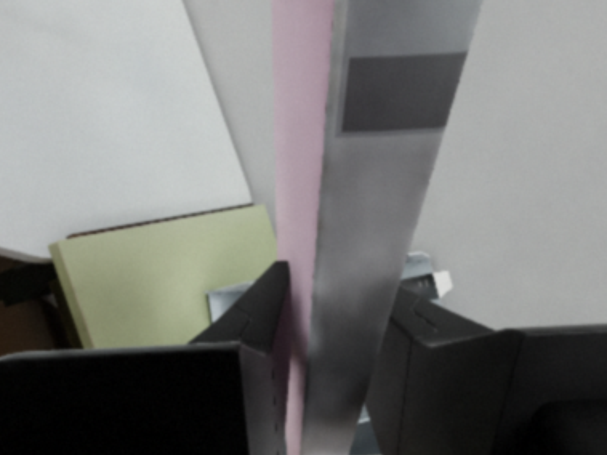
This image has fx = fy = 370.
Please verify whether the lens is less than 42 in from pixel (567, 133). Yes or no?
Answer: Yes
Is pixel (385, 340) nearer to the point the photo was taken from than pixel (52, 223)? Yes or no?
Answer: Yes
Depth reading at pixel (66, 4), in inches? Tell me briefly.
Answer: Looks like 16.2 in.
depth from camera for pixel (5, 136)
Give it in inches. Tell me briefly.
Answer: 12.0 in from the camera.
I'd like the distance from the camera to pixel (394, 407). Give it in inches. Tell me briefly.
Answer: Approximately 2.8 in.
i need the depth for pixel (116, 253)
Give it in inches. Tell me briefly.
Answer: 13.9 in or so.
